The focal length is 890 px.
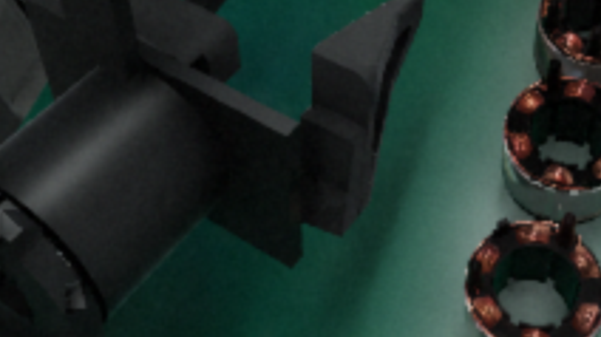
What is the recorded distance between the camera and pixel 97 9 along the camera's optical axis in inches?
8.85

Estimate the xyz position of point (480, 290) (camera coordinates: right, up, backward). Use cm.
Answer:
(6.3, -4.2, -31.5)

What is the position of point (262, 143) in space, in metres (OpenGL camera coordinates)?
(-0.011, 0.007, -0.250)

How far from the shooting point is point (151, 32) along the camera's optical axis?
10.58 inches

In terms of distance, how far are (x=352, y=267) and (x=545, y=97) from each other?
0.102m

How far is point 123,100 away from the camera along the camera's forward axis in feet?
0.836

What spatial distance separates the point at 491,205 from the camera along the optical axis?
36.4cm

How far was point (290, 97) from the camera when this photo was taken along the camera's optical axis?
1.326 feet

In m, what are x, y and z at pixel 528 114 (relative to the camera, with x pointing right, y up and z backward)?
(0.089, 0.021, -0.344)

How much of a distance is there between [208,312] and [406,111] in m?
0.120

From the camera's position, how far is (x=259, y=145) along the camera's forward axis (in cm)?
25.2

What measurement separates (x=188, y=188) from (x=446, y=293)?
13.5cm

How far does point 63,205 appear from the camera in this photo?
9.29 inches

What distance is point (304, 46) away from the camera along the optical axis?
0.416 meters

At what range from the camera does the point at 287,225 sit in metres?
0.273
